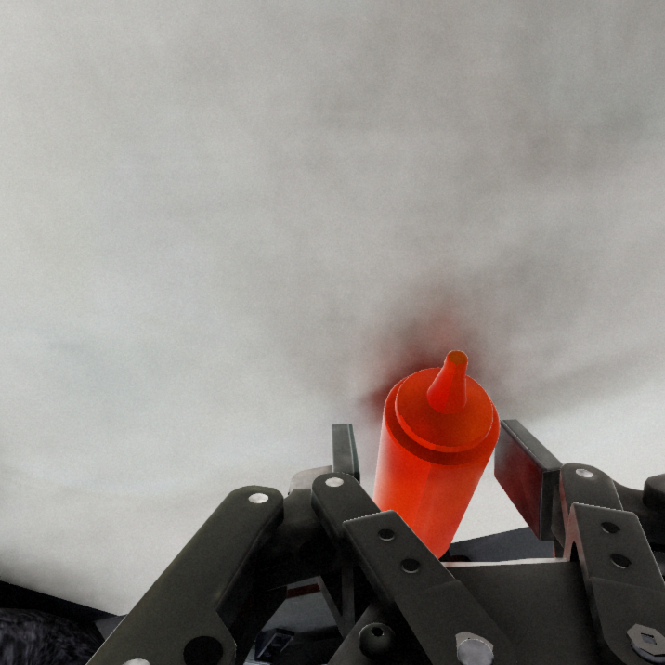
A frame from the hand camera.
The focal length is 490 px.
[request] What's the distance between the spot at (510, 332) and the spot at (625, 371)? Report lengths in centimetres.
[reply] The estimated distance from the spot at (625, 371) to the spot at (510, 332) is 5.0 cm.
[request] What depth would a depth sensor at the camera report for the red toy bottle seen at (461, 423)? Report lengths in centimetres.
[reply] The camera is separated from the red toy bottle seen at (461, 423) by 13.7 cm.
[request] Can you see whether the spot at (122, 508) or the spot at (270, 184) is farther from the camera?
[reply] For the spot at (122, 508) versus the spot at (270, 184), the deeper object is the spot at (122, 508).
[request] Please report the distance between the lens and the spot at (407, 231). Report lengths in centimetres.
[reply] The spot at (407, 231) has a depth from the camera of 12.1 cm.
